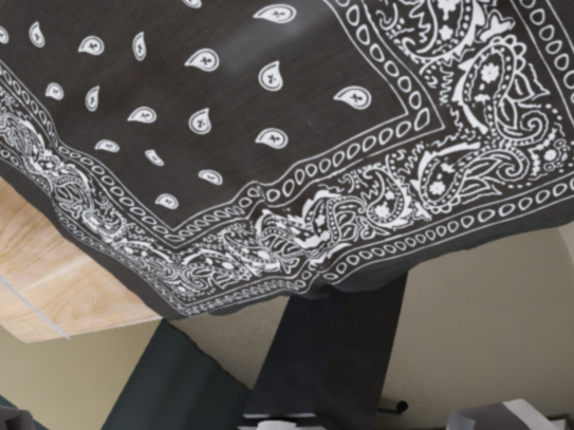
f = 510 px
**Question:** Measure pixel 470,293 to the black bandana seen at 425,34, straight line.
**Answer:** Approx. 63.0 inches.

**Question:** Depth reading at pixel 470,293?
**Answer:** Approx. 66.5 inches.

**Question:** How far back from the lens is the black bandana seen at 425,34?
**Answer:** Approx. 9.6 inches.

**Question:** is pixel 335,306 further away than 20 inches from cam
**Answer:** Yes.

